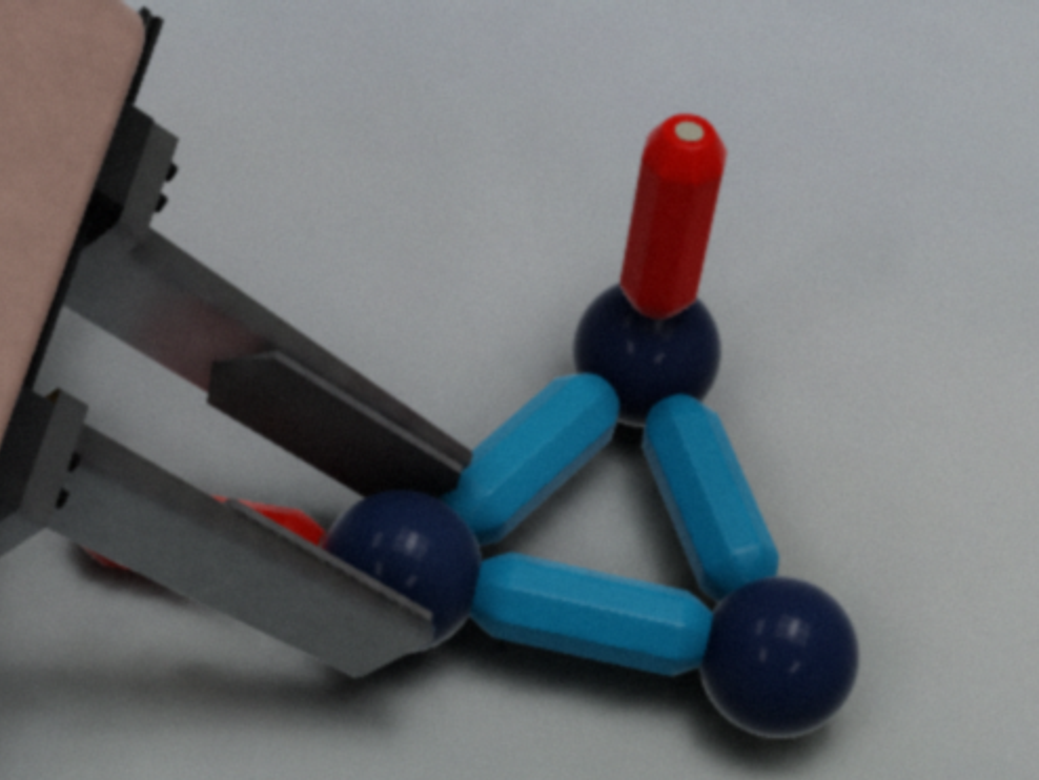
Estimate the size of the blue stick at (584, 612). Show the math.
Real size ~ 4.9 cm
Endpoints: (475, 588), (708, 640)
Size in the image = sqrt((708 - 475)**2 + (640 - 588)**2) = 239 px
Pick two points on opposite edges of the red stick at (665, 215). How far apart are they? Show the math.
Real size ~ 1.7 cm
Endpoints: (633, 208), (712, 225)
Size in the image = sqrt((712 - 633)**2 + (225 - 208)**2) = 81 px
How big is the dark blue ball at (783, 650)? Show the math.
Real size ~ 3.3 cm
Endpoints: (761, 735), (802, 580)
Size in the image = sqrt((802 - 761)**2 + (735 - 580)**2) = 160 px
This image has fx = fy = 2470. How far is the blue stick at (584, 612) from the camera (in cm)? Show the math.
Depth = focal length * real size / size in the image = 2470 * 4.9 / 239 = 50.6 cm
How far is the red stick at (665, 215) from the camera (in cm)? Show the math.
Depth = focal length * real size / size in the image = 2470 * 1.7 / 81 = 51.8 cm
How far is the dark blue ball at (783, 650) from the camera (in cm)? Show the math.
Depth = focal length * real size / size in the image = 2470 * 3.3 / 160 = 50.9 cm
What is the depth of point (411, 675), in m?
0.519
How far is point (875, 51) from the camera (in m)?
0.653
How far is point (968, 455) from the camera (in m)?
0.582
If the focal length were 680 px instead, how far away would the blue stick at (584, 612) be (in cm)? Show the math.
Depth = focal length * real size / size in the image = 680 * 4.9 / 239 = 13.9 cm
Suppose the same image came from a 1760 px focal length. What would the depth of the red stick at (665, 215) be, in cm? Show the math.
Depth = focal length * real size / size in the image = 1760 * 1.7 / 81 = 36.9 cm
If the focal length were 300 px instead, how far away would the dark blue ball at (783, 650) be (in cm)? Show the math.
Depth = focal length * real size / size in the image = 300 * 3.3 / 160 = 6.2 cm
